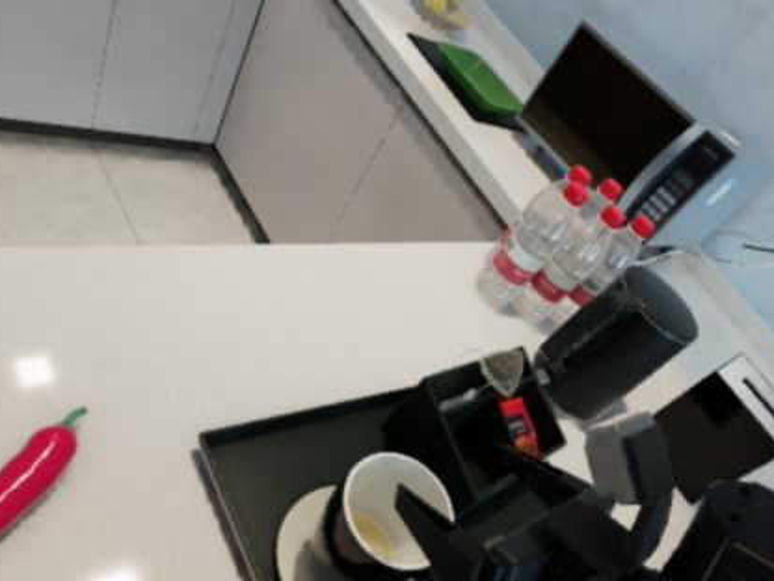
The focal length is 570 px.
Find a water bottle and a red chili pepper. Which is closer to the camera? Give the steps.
Water bottle: at (536, 229), depth ≈ 74.3 cm
Red chili pepper: at (34, 459), depth ≈ 36.6 cm
Compare the depths: 36.6 < 74.3
Closer to the camera: red chili pepper
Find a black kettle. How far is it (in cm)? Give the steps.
Pixel: (588, 347)
Edge pixels: (550, 399), (675, 291)
Size in pixels = √((675 − 550)² + (399 − 291)²) = 165 px
Actual size ≈ 21.0 cm
Distance from the camera = focal length × actual size / size in pixels = 570 × 21.0 / 165 = 72.5 cm
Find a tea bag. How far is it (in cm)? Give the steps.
Pixel: (499, 362)
Edge pixels: (501, 348), (501, 390)
Size in pixels = 390 − 348 = 42 px
Actual size ≈ 4.0 cm
Distance from the camera = focal length × actual size / size in pixels = 570 × 4.0 / 42 = 54.3 cm
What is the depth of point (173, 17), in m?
1.452
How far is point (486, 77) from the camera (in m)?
1.358
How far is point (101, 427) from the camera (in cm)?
42.8
